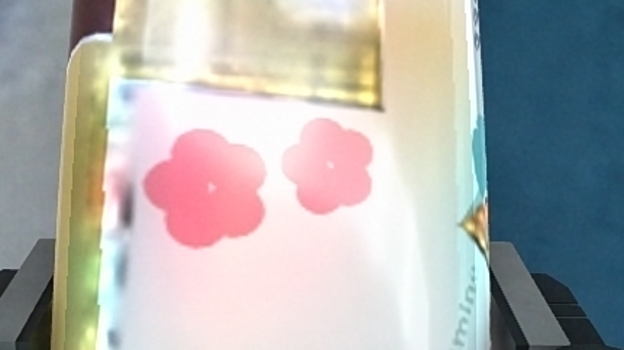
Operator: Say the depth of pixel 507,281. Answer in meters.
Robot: I'd say 0.138 meters.
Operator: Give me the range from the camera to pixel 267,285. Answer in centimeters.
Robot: 12.2 centimeters, roughly.
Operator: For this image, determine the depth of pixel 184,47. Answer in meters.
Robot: 0.128 meters from the camera.
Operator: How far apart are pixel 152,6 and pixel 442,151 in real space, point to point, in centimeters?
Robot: Close to 4.1 centimeters.
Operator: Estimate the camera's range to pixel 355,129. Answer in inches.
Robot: The depth is 5.0 inches.
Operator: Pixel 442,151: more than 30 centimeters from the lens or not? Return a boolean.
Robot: False
